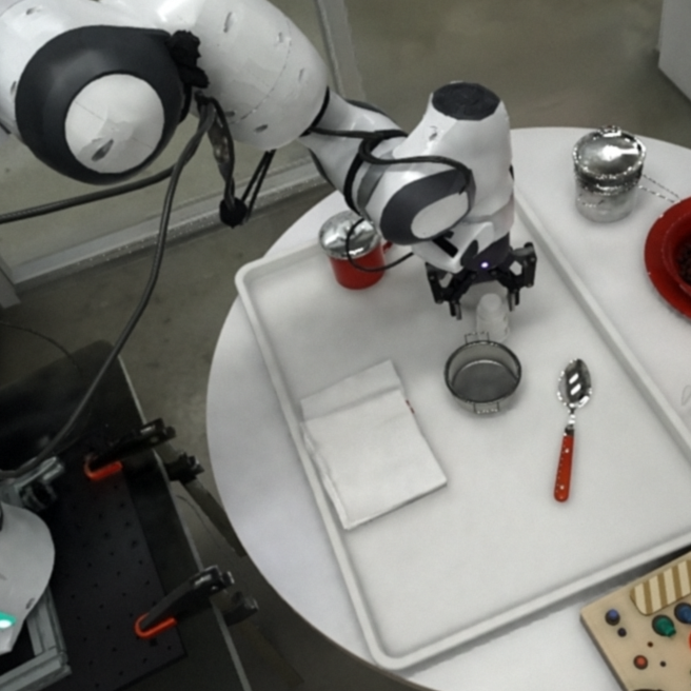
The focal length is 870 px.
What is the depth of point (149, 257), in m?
2.444
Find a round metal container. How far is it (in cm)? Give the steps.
Location: (486, 383)
Edges: (460, 407), (504, 345)
Size in pixels = √((504 − 460)² + (407 − 345)²) = 76 px
Physical size ≈ 10.0 cm
Depth = focal length × physical size ÷ size in pixels = 870 × 10.0 ÷ 76 = 114.5 cm
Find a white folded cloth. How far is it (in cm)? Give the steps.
Location: (370, 419)
Edges: (317, 469), (418, 422)
Size in pixels = √((418 − 317)² + (469 − 422)²) = 111 px
Physical size ≈ 14.2 cm
Depth = focal length × physical size ÷ size in pixels = 870 × 14.2 ÷ 111 = 111.3 cm
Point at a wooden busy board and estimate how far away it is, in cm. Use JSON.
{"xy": [653, 634], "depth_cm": 91.7}
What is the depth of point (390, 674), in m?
0.972
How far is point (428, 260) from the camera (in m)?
0.981
